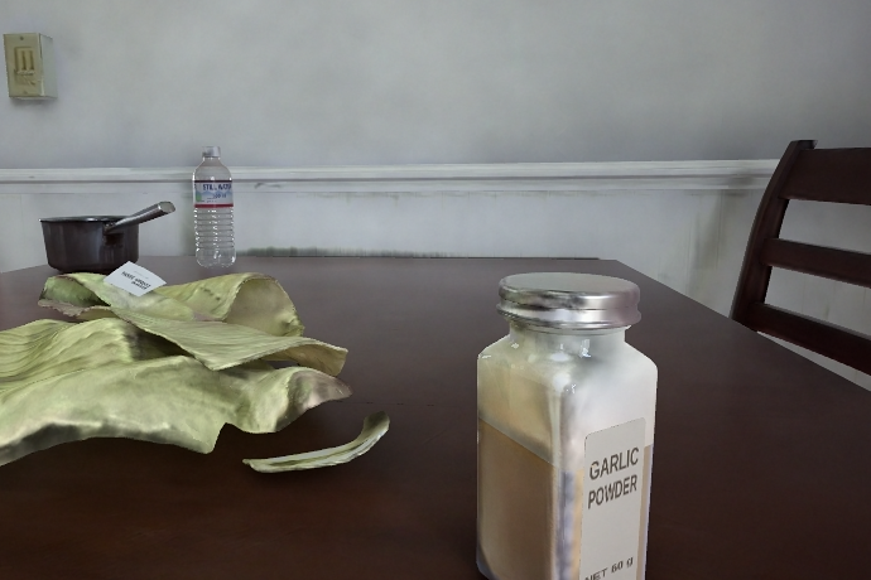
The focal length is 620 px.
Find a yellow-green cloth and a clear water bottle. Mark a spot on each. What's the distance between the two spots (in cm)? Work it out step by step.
Yellow-green cloth: pixel (196, 373), depth: about 29.3 cm
Clear water bottle: pixel (211, 255), depth: about 100.1 cm
Offset in the image plane: about 20.9 cm
Depth offset = 100.1 - 29.3 = 70.8 cm
Distance = sqrt(offset in the image plane^2 + depth offset^2) = sqrt(20.9^2 + 70.8^2) = 73.8 cm
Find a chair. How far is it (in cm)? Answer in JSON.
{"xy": [851, 183], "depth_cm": 78.4}
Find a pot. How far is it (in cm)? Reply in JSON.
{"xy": [81, 241], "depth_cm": 93.8}
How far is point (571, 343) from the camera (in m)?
0.18
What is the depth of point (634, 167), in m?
1.06
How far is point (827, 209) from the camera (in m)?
1.03
